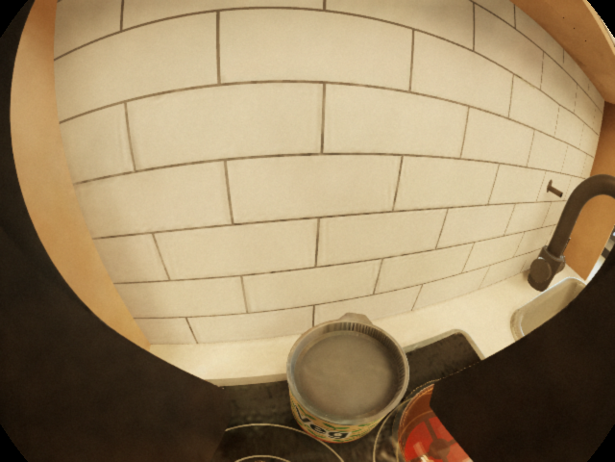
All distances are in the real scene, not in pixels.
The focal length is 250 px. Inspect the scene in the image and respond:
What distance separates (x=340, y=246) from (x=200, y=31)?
0.478 ft

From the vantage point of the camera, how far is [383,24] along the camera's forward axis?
0.093m

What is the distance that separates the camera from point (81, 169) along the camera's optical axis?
9.6cm

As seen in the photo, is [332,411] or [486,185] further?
[486,185]

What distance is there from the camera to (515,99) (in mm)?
126

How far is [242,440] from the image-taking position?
116 mm

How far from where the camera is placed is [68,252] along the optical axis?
9.3 cm

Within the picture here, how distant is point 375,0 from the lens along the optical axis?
0.279 ft

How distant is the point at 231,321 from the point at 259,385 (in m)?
0.053

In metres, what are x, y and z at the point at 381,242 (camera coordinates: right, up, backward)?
(0.050, -0.008, -0.165)

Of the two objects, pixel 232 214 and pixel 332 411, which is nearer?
pixel 332 411

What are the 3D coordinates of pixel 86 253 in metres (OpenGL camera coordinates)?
(-0.134, -0.014, -0.110)

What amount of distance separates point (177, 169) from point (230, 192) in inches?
1.21

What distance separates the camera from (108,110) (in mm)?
86

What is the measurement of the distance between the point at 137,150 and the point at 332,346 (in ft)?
0.499

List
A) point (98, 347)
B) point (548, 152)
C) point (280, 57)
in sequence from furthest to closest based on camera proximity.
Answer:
point (548, 152) > point (280, 57) > point (98, 347)

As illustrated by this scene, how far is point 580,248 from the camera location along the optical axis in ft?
0.767
